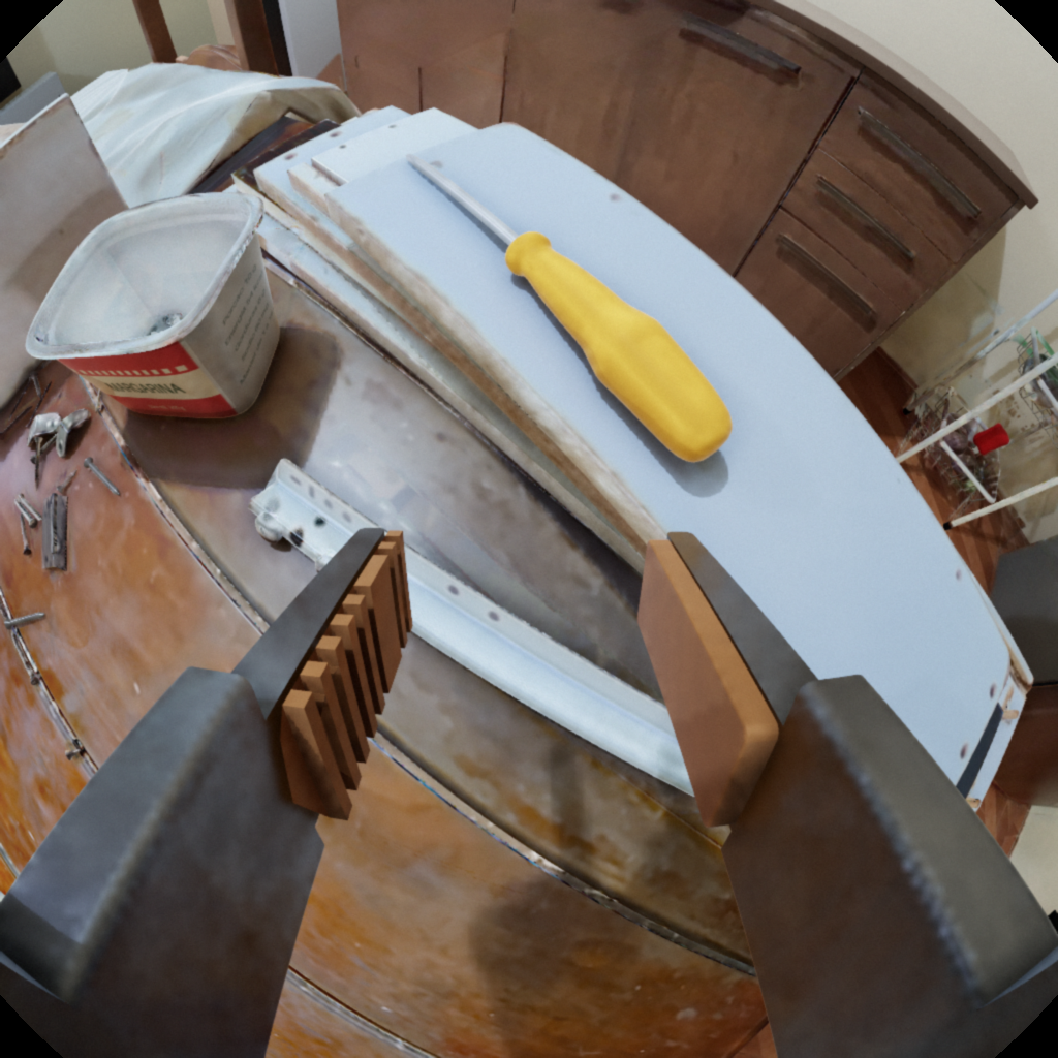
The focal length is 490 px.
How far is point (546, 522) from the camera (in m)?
0.211
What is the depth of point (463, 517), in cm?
20.8
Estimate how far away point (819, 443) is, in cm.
14.6
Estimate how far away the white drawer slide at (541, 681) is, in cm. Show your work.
Physical size ≈ 2.8 cm
Opposite edges: (527, 705), (564, 645)
Apparent size = √((564 − 527)² + (705 − 645)²) = 70 px
Distance = focal length × physical size ÷ apparent size = 490 × 2.8 ÷ 70 = 19.6 cm
